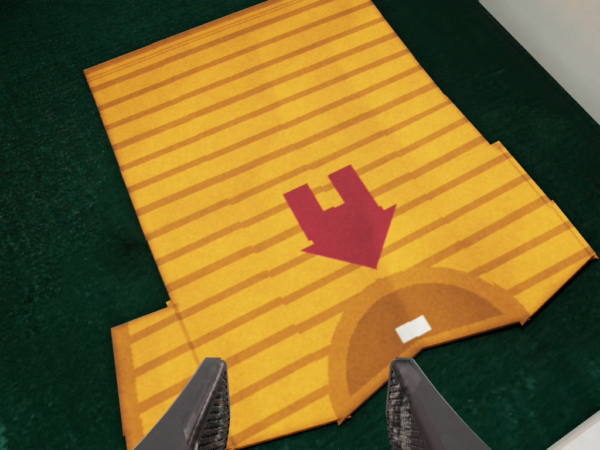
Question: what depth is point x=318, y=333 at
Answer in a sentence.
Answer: In camera coordinates, point x=318, y=333 has a depth of 36.7 cm.

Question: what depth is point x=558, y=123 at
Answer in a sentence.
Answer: In camera coordinates, point x=558, y=123 has a depth of 44.6 cm.

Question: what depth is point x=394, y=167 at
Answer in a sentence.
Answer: In camera coordinates, point x=394, y=167 has a depth of 42.5 cm.

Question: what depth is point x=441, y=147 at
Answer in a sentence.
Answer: In camera coordinates, point x=441, y=147 has a depth of 43.1 cm.

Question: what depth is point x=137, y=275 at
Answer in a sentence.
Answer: In camera coordinates, point x=137, y=275 has a depth of 39.5 cm.

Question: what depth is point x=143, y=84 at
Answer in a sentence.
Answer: In camera coordinates, point x=143, y=84 has a depth of 47.2 cm.

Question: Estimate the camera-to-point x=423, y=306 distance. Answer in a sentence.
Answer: The depth of point x=423, y=306 is 37.3 cm.

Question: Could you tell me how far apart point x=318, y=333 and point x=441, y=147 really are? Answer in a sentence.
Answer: The vector from point x=318, y=333 to point x=441, y=147 has a length of 20.9 cm.

